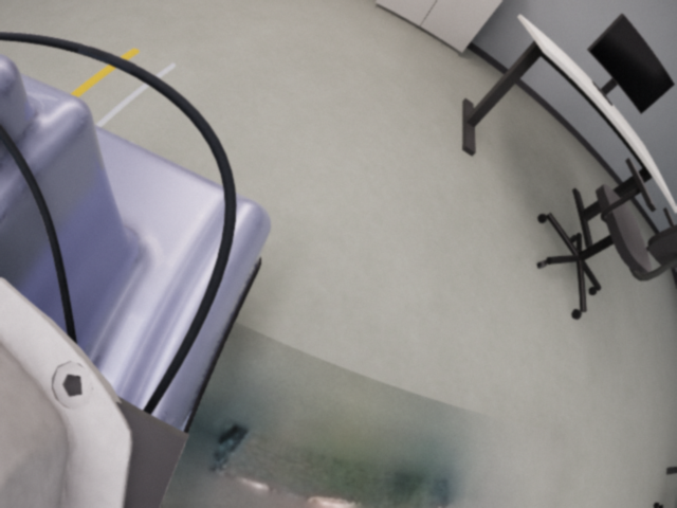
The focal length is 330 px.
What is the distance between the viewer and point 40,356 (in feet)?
0.26

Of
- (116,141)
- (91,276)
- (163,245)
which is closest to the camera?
(91,276)

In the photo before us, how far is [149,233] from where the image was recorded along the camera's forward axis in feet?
1.57

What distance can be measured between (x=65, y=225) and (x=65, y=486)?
0.888ft

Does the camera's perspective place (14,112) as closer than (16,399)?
No

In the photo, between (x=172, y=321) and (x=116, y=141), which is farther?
(x=116, y=141)

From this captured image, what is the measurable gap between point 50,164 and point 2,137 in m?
0.06

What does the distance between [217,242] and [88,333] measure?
249mm

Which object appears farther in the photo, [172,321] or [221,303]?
[221,303]

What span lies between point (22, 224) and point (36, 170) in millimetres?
45

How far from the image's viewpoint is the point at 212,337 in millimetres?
466

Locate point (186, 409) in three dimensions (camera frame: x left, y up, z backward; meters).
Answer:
(0.227, -0.232, -0.417)

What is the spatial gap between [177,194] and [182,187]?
1.7 centimetres

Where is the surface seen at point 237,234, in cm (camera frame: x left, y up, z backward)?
(16.5, 3.2, -51.9)

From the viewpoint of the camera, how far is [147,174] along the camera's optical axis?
0.52 m

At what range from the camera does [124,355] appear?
1.272 feet

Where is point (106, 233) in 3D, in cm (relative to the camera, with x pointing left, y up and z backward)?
(28.4, 2.5, -33.2)

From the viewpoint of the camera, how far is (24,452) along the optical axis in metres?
0.04

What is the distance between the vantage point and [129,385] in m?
0.37

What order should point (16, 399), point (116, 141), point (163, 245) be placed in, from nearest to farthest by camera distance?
point (16, 399) < point (163, 245) < point (116, 141)

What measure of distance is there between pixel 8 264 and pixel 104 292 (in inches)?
8.78

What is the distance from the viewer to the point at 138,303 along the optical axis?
1.401 feet

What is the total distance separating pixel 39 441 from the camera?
0.173ft
